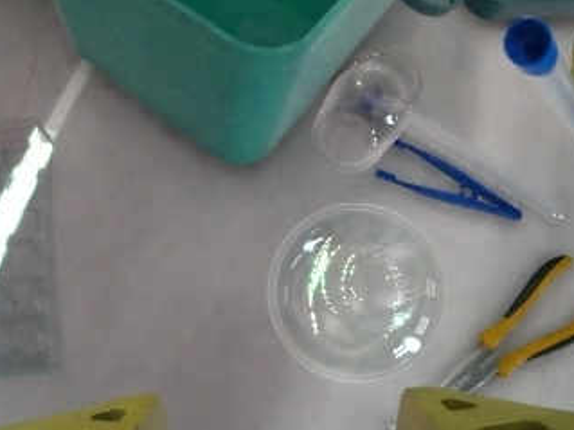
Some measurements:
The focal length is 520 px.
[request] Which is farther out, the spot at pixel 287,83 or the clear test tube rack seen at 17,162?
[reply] The clear test tube rack seen at 17,162 is the more distant one.
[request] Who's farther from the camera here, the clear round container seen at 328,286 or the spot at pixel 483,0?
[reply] That would be the spot at pixel 483,0.
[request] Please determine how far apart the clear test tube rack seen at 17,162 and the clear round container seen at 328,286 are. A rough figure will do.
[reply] roughly 7 inches
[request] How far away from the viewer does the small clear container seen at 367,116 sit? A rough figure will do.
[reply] The small clear container seen at 367,116 sits about 9 inches away.
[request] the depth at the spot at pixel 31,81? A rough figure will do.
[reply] Its depth is about 11 inches.
